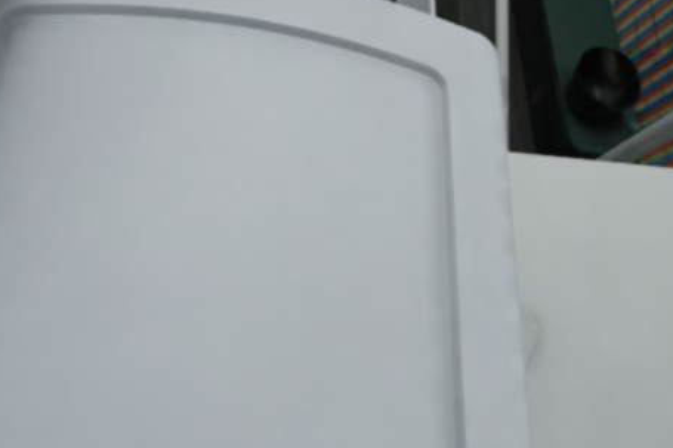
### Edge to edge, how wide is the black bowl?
Approx. 0.144 m.

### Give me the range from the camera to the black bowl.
Approx. 1.198 m.

